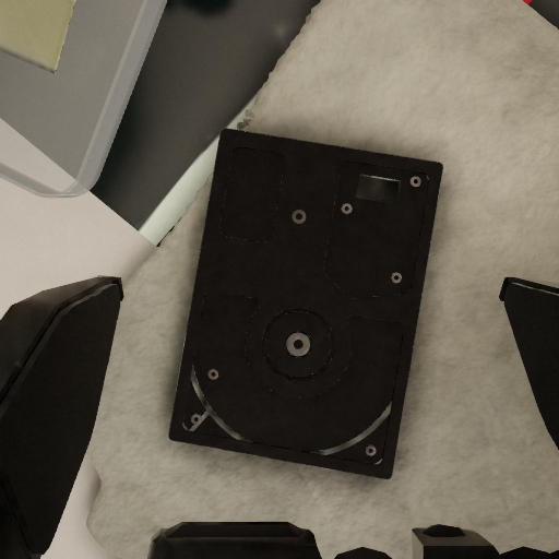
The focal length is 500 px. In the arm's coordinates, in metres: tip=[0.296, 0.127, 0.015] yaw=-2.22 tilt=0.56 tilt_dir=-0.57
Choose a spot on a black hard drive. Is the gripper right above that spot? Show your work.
Black hard drive: pixel (253, 340)
Where the gripper would land: (312, 286)
Offset right in the image ≈ -0.019 m
Offset up in the image ≈ -0.017 m
Image right, in the arm's axes = (cos(yaw), sin(yaw)) = (cos(-2.22), sin(-2.22)) = (-0.605, -0.797)
Image up, in the arm's axes = (-sin(yaw), cos(yaw)) = (0.797, -0.605)
Move = offset right × image right + offset up × image up = -0.019 × (-0.605, -0.797) + (-0.017) × (0.797, -0.605) = (-0.002, 0.025) m
Goal = tip + move = (0.296, 0.127) + (-0.002, 0.025) = (0.294, 0.152) m
Length of the move = √((-0.002)² + 0.025²) = 0.025 m
Lined up (within 0.02 m)? 0.025 ≥ 0.02, so no
